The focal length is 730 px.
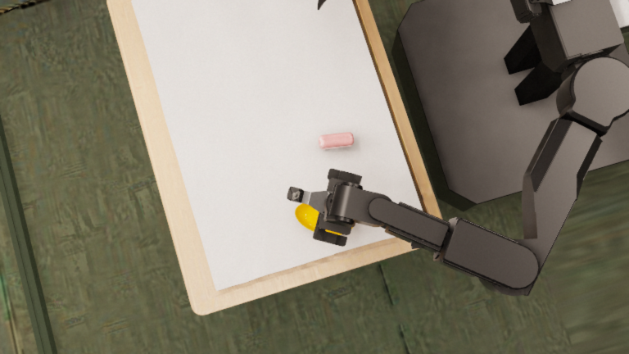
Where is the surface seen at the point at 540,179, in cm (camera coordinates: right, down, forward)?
(40.9, 0.5, 131.2)

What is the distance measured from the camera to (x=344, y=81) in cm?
168.0

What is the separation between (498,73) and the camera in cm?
205.2

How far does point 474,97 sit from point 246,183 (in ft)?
2.493

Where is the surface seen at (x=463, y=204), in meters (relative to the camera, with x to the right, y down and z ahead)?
(0.430, 0.079, 2.098)

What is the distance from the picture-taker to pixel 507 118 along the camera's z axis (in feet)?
6.668

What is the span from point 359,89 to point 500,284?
605 millimetres

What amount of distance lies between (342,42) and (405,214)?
0.554 metres

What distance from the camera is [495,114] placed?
203.5cm

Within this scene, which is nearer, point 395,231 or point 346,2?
point 395,231

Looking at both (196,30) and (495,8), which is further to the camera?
(495,8)

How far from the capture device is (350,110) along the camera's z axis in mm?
1670

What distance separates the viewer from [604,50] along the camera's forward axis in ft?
4.374

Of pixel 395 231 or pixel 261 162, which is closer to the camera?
pixel 395 231

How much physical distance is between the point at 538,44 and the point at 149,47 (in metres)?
0.874

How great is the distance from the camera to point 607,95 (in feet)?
4.294

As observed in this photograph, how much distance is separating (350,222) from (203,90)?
560 mm

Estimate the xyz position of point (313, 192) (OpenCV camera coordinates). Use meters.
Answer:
(-0.002, 0.031, 1.417)

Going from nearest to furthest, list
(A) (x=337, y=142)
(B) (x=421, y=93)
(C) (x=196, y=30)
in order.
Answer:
(A) (x=337, y=142), (C) (x=196, y=30), (B) (x=421, y=93)

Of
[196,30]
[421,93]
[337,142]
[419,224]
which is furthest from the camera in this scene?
[421,93]

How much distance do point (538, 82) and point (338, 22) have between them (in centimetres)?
54.5

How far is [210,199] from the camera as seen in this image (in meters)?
1.647

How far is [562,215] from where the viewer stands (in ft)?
4.274
